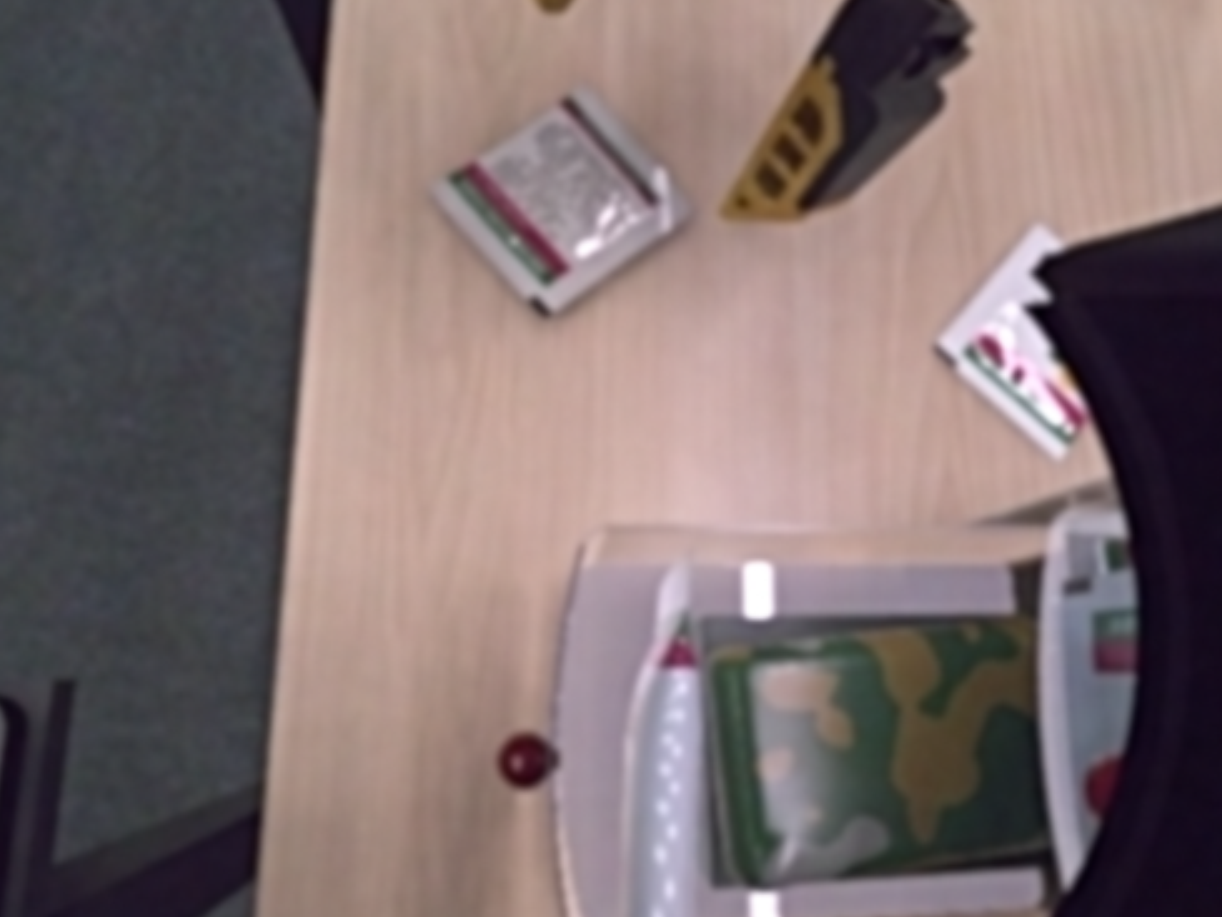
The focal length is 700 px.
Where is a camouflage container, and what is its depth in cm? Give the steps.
Pixel: (942, 732)
Edges: (870, 634), (897, 871)
Apparent size = sqrt((897 - 870)^2 + (871 - 634)^2) = 239 px
Actual size: about 6.4 cm
Depth = focal length * actual size / apparent size = 700 * 6.4 / 239 = 18.7 cm
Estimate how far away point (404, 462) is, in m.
0.255
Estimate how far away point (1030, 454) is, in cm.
28.8
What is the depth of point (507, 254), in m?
0.268
